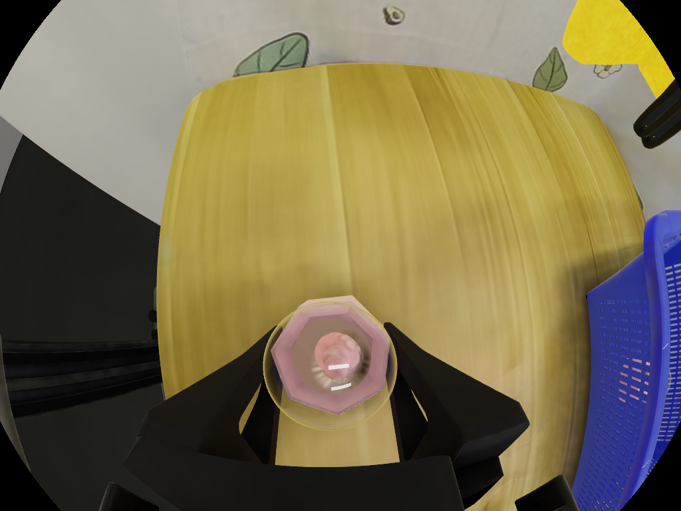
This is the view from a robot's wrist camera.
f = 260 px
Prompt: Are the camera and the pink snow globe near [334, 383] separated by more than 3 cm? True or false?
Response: true

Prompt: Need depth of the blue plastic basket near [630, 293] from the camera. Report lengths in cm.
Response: 9.7 cm

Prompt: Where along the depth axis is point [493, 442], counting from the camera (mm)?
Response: 42 mm

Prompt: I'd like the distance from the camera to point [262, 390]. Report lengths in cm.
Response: 9.6 cm

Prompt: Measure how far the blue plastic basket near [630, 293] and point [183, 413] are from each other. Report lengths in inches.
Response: 9.6 in

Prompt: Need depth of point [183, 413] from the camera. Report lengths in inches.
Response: 1.8 in

